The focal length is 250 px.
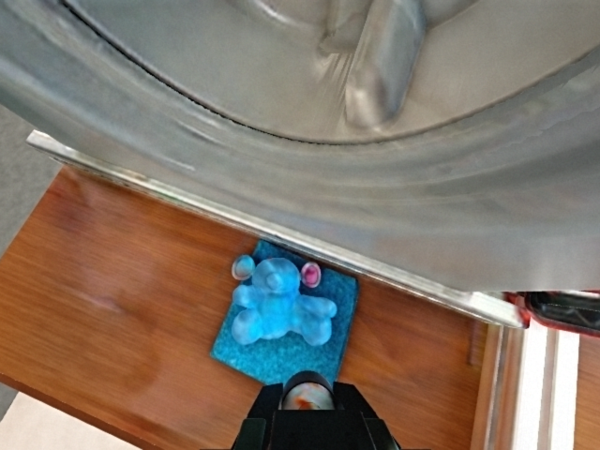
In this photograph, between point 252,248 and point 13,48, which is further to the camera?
point 252,248

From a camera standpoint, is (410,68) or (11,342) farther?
(11,342)

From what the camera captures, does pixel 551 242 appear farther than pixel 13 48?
No

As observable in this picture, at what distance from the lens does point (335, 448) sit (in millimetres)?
66

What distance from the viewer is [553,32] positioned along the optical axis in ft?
0.266

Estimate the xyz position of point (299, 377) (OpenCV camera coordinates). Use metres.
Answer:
(-0.001, 0.089, 0.147)

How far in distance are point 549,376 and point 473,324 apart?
52mm

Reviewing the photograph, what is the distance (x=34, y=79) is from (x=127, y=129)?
0.042 meters

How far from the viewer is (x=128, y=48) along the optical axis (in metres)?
0.135

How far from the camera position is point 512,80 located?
8.8 centimetres

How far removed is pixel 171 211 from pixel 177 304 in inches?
3.44

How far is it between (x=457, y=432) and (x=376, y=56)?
269mm

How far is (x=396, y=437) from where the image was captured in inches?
7.75

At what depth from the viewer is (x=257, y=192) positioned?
0.164 meters

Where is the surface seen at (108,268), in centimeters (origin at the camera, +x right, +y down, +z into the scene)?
(-17.5, 4.0, 22.5)

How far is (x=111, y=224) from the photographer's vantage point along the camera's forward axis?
23.6cm

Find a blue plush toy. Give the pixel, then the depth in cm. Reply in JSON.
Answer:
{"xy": [292, 311], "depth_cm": 19.0}

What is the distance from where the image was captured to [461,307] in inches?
7.56
